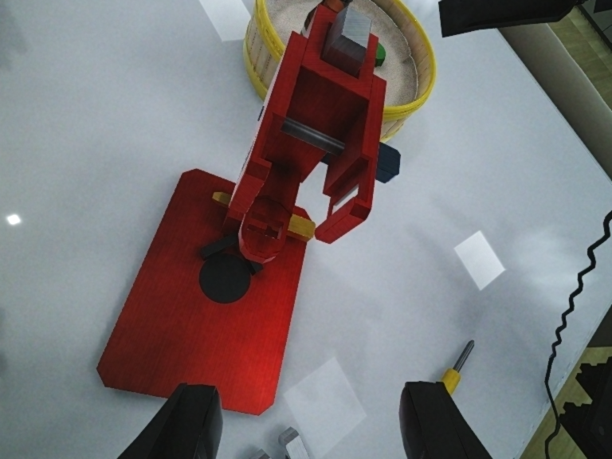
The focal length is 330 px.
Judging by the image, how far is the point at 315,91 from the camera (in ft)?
0.414

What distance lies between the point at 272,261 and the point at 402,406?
182 mm

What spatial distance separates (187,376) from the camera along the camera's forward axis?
0.225 m

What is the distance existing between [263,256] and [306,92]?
7.2 centimetres

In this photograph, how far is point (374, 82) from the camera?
0.130 m

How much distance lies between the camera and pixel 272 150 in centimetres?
16.3

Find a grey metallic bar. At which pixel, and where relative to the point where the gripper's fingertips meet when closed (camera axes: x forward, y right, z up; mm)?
(348, 52), offset (5, 14, 125)

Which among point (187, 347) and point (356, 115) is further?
point (187, 347)

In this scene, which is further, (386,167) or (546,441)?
(546,441)

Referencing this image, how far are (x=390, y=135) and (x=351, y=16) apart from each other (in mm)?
275

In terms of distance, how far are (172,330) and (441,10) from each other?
10.66 inches

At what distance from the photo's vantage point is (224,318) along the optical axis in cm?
24.7

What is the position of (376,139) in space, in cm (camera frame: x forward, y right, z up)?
(11.9, 2.6, 3.3)

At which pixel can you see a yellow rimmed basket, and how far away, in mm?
(424,84), 382 mm

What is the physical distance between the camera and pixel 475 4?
18.8 cm

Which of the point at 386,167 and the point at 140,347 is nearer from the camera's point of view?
the point at 386,167

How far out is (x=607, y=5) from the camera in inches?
4.91

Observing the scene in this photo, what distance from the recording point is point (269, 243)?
0.157m

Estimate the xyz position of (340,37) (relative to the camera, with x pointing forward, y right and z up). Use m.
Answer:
(0.116, 0.012, 0.068)

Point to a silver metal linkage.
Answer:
(291,436)
